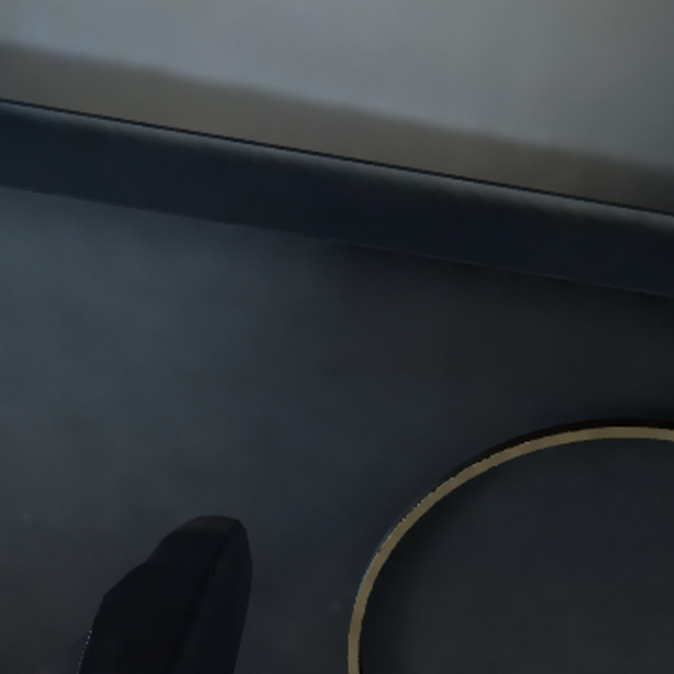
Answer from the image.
Q1. Is the thin gold ring leftward or rightward of the gripper?
A1. right

Q2. How far is pixel <470, 64> from my fingertips? Report lengths in mm.
A2. about 57 mm

Q3. If the end effector travels 70 mm straight along where it's pointed, does it stop short of the thin gold ring?
A3. no

